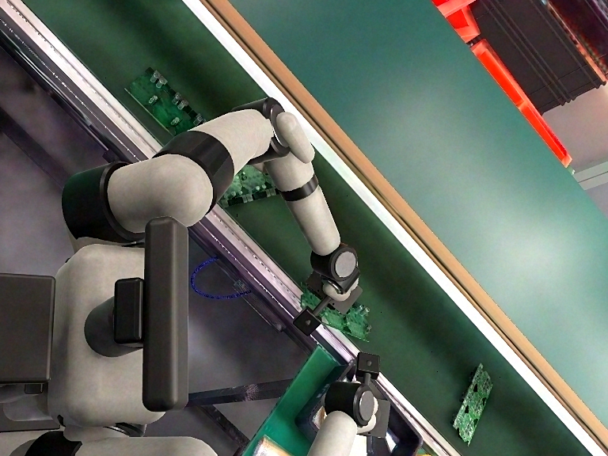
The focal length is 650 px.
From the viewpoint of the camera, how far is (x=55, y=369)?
2.385 ft

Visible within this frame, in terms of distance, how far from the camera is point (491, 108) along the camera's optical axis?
125.5 centimetres

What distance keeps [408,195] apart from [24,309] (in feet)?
2.073

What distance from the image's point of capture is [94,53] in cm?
129.3

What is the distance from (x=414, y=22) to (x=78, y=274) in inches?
31.16

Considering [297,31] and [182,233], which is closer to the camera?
[182,233]

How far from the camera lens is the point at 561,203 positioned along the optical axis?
50.94 inches

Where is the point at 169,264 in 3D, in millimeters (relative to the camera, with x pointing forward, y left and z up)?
(601, 123, -34)

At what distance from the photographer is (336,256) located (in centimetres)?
109.0

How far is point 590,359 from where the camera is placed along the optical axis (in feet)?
3.983

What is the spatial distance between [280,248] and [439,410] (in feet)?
1.766

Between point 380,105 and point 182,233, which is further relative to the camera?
point 380,105

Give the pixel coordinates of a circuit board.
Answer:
[465, 425]

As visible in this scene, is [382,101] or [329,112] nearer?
[329,112]

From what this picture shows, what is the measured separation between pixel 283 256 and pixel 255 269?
76 mm

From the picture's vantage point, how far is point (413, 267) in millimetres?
1590

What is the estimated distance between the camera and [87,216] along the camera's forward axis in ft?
2.396

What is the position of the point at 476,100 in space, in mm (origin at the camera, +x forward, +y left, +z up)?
(1239, -328, 242)
